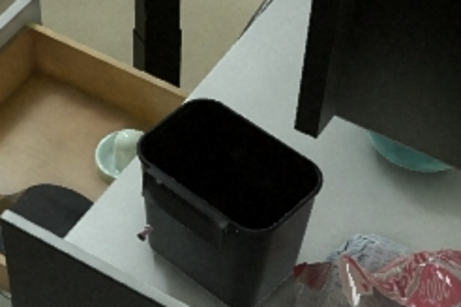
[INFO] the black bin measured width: 0.22 m
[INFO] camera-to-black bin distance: 1.37 m
